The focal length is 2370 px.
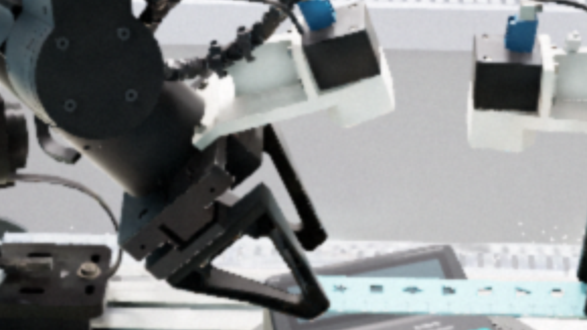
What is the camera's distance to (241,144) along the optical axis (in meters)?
1.095

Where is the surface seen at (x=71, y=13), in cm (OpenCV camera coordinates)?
(-9.2, -6.3, 98.5)

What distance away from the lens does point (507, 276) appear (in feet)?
4.941

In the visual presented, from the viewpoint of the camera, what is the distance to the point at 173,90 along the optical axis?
109.0 cm

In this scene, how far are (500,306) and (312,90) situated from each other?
15.0 centimetres

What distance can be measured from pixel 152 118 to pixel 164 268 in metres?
0.070

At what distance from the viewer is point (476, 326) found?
4.270 ft

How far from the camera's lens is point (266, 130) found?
1145mm

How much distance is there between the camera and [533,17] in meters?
1.067

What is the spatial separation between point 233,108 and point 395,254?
0.264 metres

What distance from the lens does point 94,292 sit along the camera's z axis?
4.751 ft

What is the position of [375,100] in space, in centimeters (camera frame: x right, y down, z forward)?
(3.8, -3.0, 108.3)

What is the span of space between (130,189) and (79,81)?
12.0 cm

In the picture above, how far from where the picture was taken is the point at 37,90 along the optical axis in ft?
3.237
